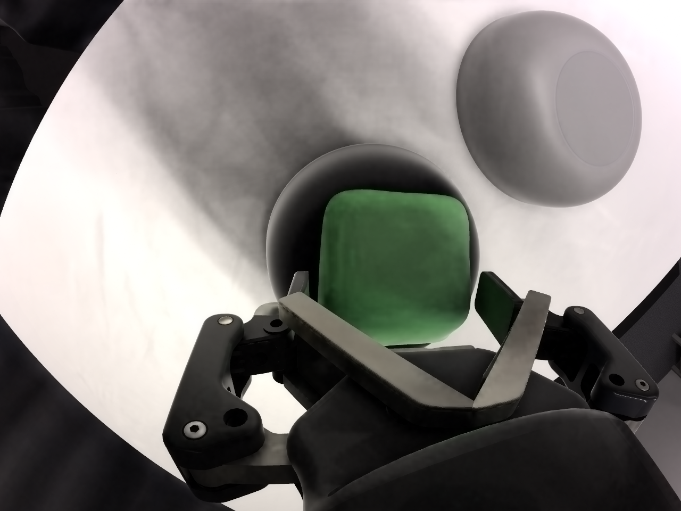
Side of the point at x=481, y=158 with respect to the end effector: left or right?
Right.

Is the point at x=479, y=36 right of the gripper or left of it?
Right.

Gripper needs to face the point at x=276, y=185. What's the shift across and up/down?
Left by 76 mm; up by 34 mm.

Please tell me how far I should go up or down in the gripper's frame to center on the point at x=481, y=158.
Up by 59 mm.

how far do the fingers have to go forward to get to the point at x=479, y=36
85 mm.

In the wrist-mounted camera's frame, is an up or a down shift needed to point at the point at x=479, y=36?
Up.

